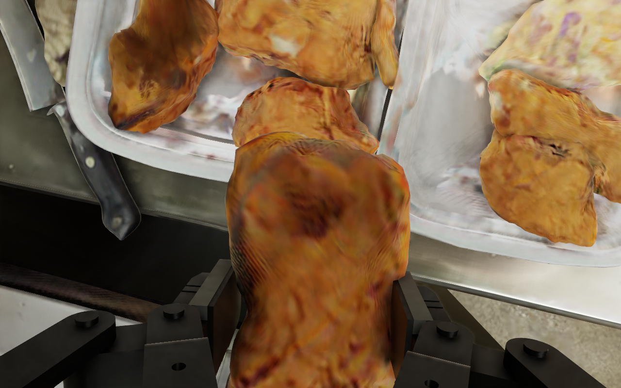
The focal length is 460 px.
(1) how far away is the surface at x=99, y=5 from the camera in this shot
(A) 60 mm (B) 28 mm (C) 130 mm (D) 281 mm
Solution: (D)
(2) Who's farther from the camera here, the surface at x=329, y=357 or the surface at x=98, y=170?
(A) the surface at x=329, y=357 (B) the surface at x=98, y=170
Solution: (B)
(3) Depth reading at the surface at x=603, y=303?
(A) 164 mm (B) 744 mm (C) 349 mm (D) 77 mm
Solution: (C)
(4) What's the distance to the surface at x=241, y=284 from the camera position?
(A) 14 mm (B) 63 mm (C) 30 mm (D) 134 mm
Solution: (D)
